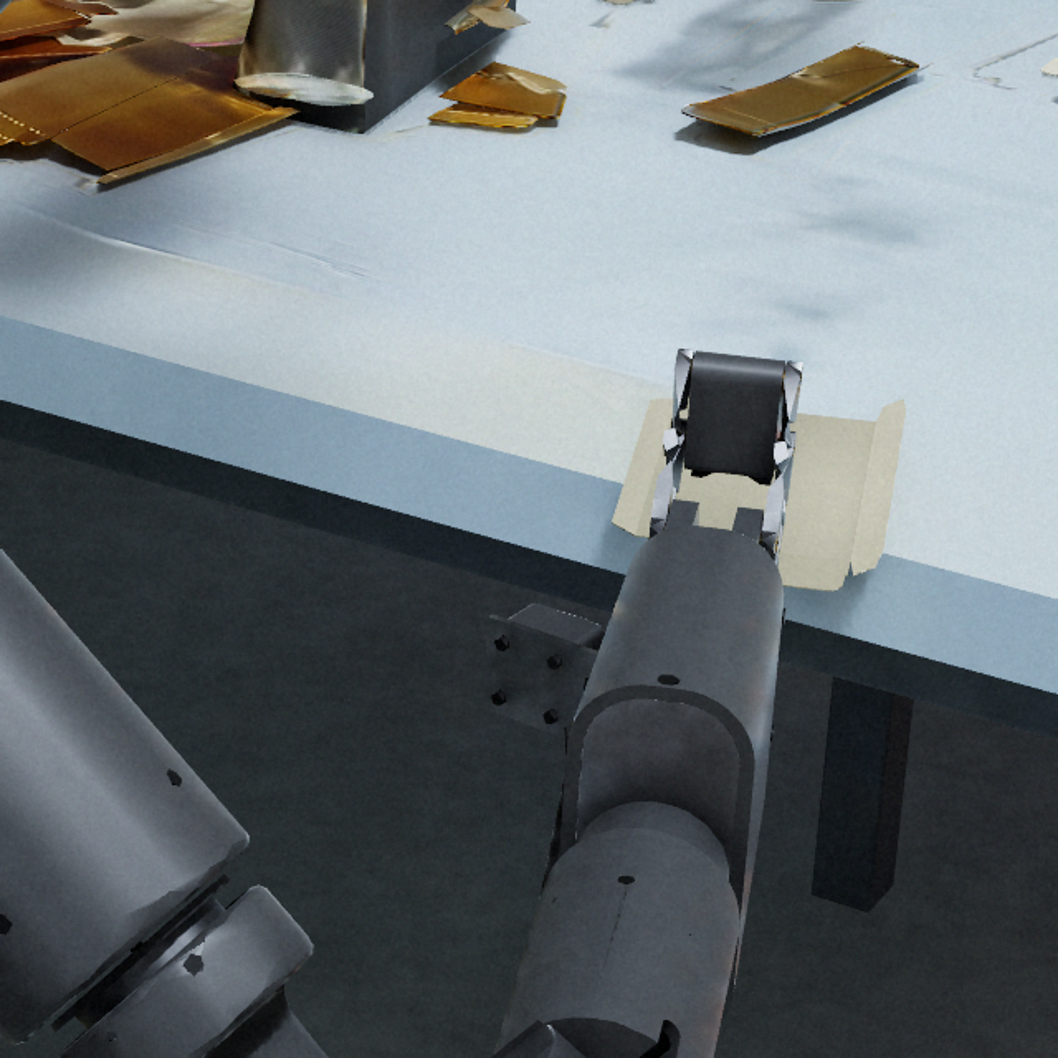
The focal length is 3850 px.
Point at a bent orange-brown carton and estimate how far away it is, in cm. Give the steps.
Position in the image: (506, 90)
Edge pixels: (448, 89), (565, 101)
Apparent size = √((565 - 448)² + (101 - 89)²) = 118 px
Actual size ≈ 4.5 cm
Distance from the camera = focal length × actual size / apparent size = 3850 × 4.5 / 118 = 146.8 cm
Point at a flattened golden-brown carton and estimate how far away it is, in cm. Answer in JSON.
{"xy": [767, 114], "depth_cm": 144.9}
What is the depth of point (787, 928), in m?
2.359
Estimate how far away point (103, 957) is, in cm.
77.1
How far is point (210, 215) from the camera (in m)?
1.350
